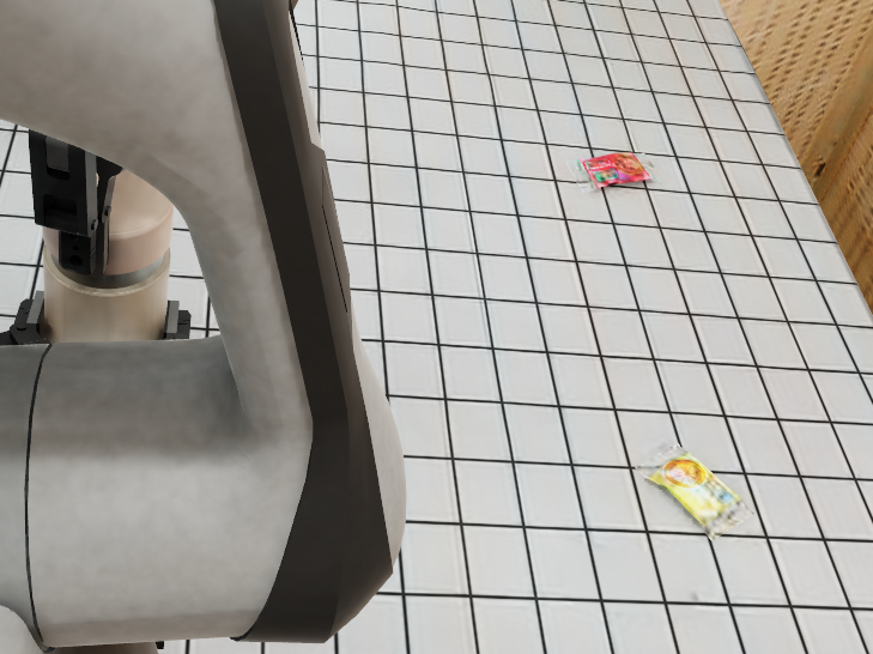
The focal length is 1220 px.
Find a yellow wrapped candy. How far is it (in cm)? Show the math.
Pixel: (725, 503)
Edges: (657, 455), (734, 526)
Apparent span = √((734 - 657)² + (526 - 455)²) = 105 px
Real span ≈ 6.4 cm
Distance from the camera = focal length × real span / apparent span = 1220 × 6.4 / 105 = 74.4 cm
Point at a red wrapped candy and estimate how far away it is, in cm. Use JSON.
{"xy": [611, 168], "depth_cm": 99.4}
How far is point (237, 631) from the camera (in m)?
0.377
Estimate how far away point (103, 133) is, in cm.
26.6
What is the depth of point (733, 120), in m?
1.095
